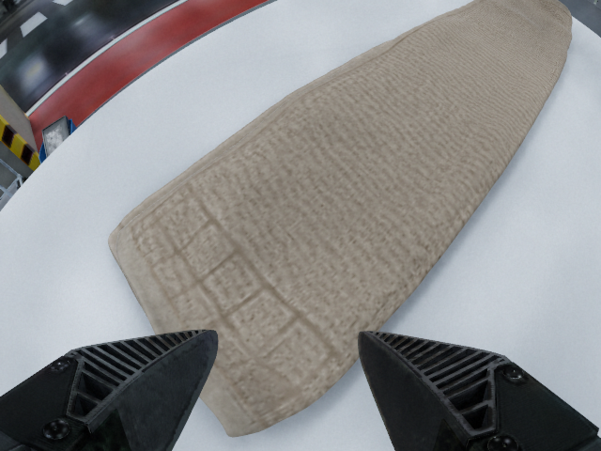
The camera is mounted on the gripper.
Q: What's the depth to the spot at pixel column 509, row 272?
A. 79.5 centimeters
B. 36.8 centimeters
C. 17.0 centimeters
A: C. 17.0 centimeters
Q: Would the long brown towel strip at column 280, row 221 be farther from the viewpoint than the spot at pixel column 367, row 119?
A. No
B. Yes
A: A. No
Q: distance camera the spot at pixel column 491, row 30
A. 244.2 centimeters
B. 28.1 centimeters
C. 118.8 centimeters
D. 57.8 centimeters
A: B. 28.1 centimeters
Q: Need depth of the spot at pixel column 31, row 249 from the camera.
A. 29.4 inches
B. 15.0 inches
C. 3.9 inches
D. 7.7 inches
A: D. 7.7 inches
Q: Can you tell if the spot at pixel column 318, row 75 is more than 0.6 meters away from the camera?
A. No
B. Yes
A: A. No
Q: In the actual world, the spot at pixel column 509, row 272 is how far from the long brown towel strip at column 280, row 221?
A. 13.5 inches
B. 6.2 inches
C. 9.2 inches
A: B. 6.2 inches
